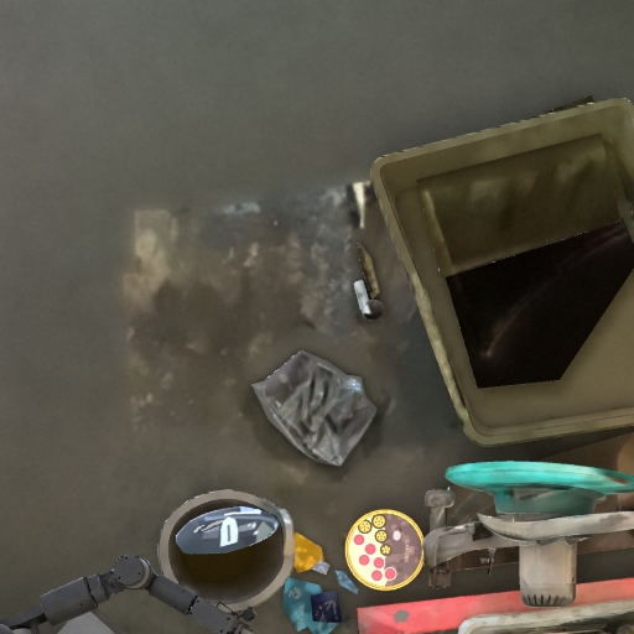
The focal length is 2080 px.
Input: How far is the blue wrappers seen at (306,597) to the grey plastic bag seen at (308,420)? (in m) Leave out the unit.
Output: 0.38
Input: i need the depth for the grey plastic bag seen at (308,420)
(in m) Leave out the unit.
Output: 4.49
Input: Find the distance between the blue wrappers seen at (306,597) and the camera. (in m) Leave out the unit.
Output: 4.44
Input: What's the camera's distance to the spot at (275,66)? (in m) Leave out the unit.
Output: 4.65
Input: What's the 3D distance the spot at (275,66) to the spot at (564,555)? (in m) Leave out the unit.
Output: 1.29
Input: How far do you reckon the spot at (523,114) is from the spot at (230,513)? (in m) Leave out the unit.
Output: 1.13
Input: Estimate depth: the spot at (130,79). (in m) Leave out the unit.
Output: 4.65
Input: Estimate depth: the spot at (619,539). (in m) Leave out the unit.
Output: 4.42
